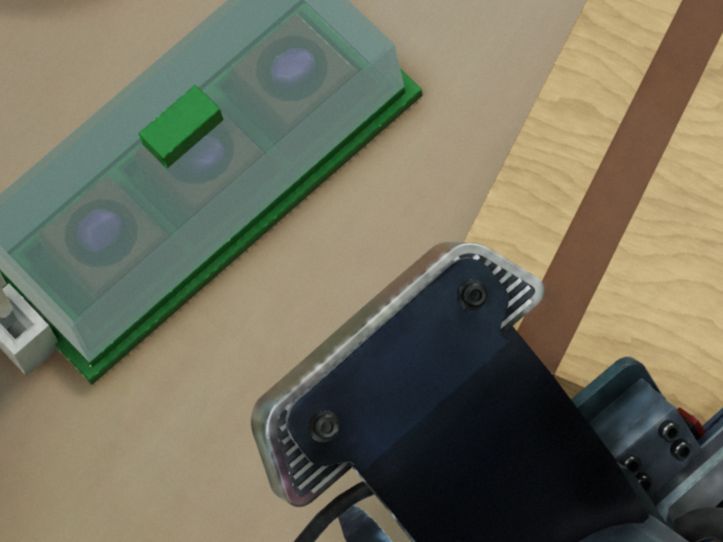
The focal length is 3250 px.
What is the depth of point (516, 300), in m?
0.768
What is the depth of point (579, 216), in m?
0.977
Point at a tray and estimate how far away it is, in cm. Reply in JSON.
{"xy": [17, 334], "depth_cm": 104.0}
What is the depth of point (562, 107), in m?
0.991
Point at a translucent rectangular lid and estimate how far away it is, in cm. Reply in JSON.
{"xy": [122, 261], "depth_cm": 100.5}
